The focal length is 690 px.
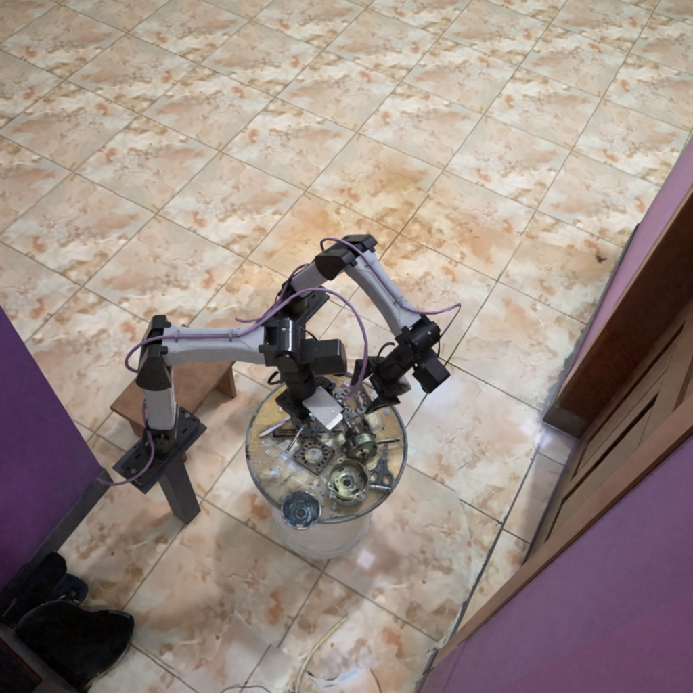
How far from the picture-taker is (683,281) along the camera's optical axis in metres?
1.562

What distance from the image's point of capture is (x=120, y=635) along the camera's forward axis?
5.865 ft

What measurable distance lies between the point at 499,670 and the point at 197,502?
126.5 cm

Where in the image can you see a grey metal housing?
(298, 495)

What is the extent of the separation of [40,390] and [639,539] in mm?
1343

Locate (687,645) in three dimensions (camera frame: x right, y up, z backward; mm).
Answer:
(232, -203, -471)

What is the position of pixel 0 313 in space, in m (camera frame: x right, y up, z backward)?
(-0.659, 0.062, -1.318)

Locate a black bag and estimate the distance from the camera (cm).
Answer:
(109, 631), 177.9 cm

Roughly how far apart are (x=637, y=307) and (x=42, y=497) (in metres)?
1.558

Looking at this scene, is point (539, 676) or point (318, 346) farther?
point (318, 346)

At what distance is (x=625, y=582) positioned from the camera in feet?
1.790

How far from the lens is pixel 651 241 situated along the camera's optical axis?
1919 mm

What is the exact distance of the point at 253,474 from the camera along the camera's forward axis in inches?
63.37

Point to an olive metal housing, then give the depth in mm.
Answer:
(356,470), 1599 mm

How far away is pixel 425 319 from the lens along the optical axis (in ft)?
4.704

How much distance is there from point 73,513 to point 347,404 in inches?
33.69

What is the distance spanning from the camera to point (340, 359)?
127.7 cm

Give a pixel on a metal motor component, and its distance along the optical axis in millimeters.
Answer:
[356,440], 1584 millimeters

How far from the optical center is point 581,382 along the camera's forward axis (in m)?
2.006

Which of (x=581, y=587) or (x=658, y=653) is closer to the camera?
(x=658, y=653)

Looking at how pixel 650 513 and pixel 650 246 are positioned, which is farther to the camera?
pixel 650 246
